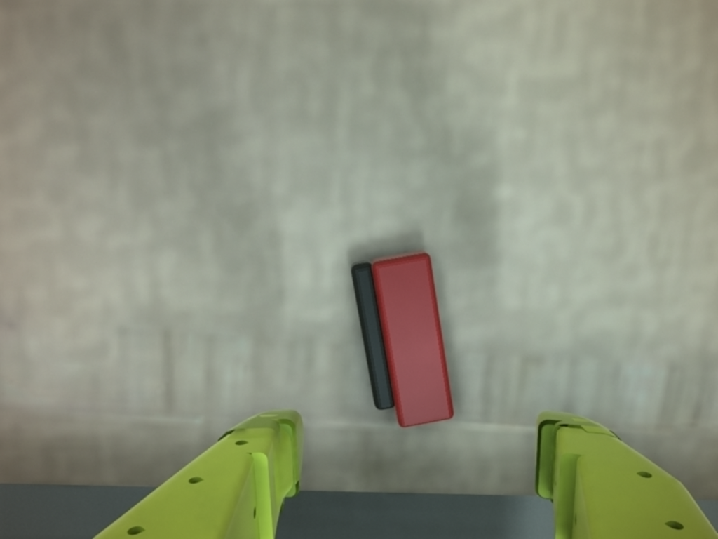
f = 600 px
What's the distance to the red block at (x=389, y=288) from the camera position?
1) 9.4 in
2) 4.4 in
Answer: 2
Where along the depth axis is the spot at pixel (x=639, y=61), counting from the camera?
1) 2.3 in
2) 8.8 in
3) 4.5 in
4) 17.0 in
Answer: 3
Work out how far the spot at pixel (x=409, y=381) is from the camera's viewpoint.
1) 2.2 in
2) 9.5 in
3) 19.9 in
4) 4.6 in
Answer: 4
What is the depth value of the spot at pixel (x=192, y=35)?
1) 2.2 in
2) 4.3 in
3) 8.3 in
Answer: 2
